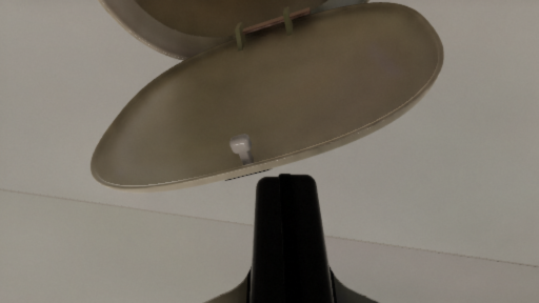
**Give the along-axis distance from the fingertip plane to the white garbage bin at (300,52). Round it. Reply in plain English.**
About 9 centimeters along the axis.

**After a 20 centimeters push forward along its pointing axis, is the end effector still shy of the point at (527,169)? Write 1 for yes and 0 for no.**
1

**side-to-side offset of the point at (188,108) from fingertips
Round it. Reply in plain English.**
For the point at (188,108): 3 centimeters to the left.

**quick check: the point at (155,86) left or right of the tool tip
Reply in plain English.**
It's left for the point at (155,86).

